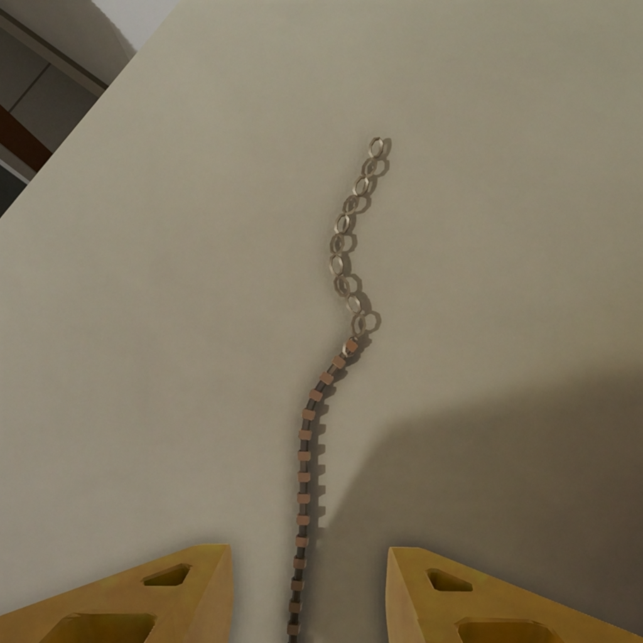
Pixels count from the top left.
the surface at 397,95 sideways distance from gripper - 0.7 in to the right
forward gap from the jaw tips along the approach axis to the beaded bracelet - 1.0 in
the surface at 397,95 forward separation from the fingertips along the approach axis - 2.5 in
lateral correction for the surface at 404,106 - right
hand-cam up/down offset from the gripper axis to the beaded bracelet - 0.5 in up
